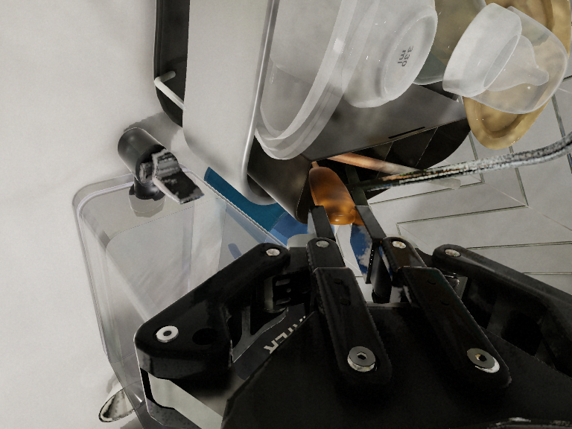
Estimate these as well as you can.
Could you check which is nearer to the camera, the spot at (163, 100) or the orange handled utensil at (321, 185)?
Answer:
The orange handled utensil at (321, 185).
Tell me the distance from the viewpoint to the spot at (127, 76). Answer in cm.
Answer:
25.6 centimeters.
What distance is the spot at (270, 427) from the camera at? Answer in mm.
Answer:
64 millimeters.
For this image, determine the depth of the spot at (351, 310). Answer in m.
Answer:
0.085 meters.
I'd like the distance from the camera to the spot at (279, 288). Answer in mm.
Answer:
119 millimeters.
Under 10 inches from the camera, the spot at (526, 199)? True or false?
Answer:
False.
